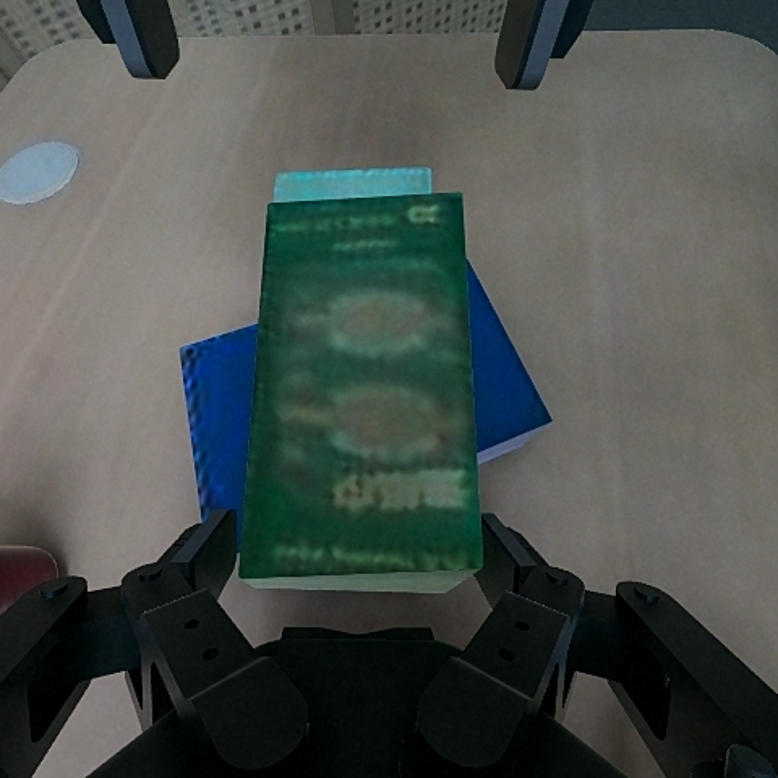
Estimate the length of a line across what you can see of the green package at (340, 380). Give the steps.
Physical size ≈ 7.8 cm
Endpoints: (252, 380), (472, 380)
Apparent size = 472 - 252 = 220 px
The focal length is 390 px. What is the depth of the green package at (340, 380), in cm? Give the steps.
Depth = focal length * physical size / apparent size = 390 * 7.8 / 220 = 13.8 cm
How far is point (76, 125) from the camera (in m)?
0.348
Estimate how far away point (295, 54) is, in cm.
35.9
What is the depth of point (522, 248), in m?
0.256
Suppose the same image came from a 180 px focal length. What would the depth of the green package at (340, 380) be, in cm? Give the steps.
Depth = focal length * physical size / apparent size = 180 * 7.8 / 220 = 6.4 cm
